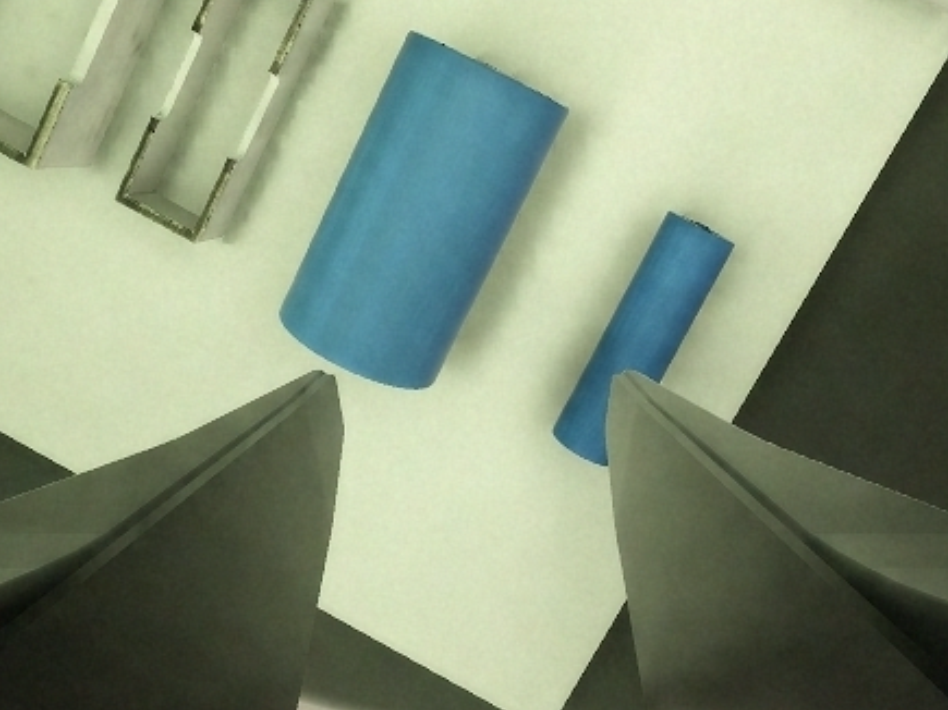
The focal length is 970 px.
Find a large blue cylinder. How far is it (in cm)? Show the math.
Location: (358, 275)
Edges: (346, 369), (491, 65)
Size in pixels = √((491 − 346)² + (369 − 65)²) = 337 px
Real size ≈ 5.8 cm
Depth = focal length × real size ÷ size in pixels = 970 × 5.8 ÷ 337 = 16.7 cm
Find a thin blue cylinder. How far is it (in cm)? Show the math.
Location: (639, 312)
Edges: (579, 456), (703, 224)
Size in pixels = √((703 − 579)² + (456 − 224)²) = 263 px
Real size ≈ 5.0 cm
Depth = focal length × real size ÷ size in pixels = 970 × 5.0 ÷ 263 = 18.4 cm
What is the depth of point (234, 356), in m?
0.205
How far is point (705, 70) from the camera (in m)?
0.188
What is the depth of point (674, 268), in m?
0.179
